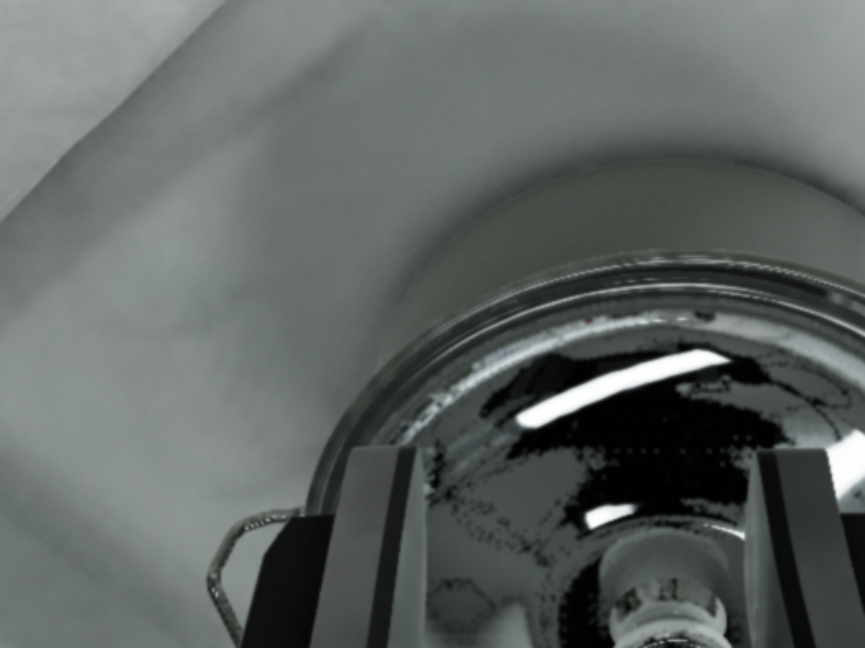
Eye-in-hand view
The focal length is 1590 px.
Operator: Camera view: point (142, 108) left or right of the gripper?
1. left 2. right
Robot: 1
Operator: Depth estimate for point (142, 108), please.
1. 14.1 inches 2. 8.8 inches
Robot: 2
